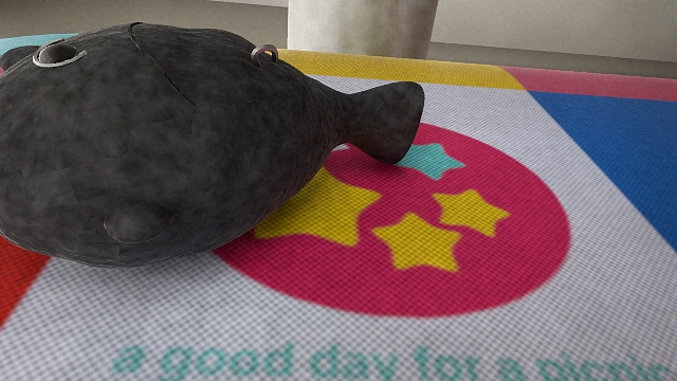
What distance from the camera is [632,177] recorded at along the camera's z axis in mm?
187

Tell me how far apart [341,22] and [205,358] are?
0.383 metres

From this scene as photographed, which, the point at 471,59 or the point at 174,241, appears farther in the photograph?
the point at 471,59

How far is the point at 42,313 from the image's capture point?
0.107 metres

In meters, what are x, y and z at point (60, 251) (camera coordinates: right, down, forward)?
(-0.060, 0.013, 0.099)

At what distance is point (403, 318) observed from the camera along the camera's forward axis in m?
0.116

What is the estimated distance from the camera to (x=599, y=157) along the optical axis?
19.9cm

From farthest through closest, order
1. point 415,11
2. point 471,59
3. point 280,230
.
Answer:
point 471,59
point 415,11
point 280,230

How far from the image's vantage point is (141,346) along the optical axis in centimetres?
10.2

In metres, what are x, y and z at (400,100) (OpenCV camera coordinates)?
(0.022, -0.032, 0.160)

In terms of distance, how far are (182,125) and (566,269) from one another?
0.116m

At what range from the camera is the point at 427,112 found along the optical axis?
221 mm

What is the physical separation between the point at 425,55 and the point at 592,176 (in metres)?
0.335

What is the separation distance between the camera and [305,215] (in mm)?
146

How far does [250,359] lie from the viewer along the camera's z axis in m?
0.102

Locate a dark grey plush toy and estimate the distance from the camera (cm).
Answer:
[200,105], 10.1 cm
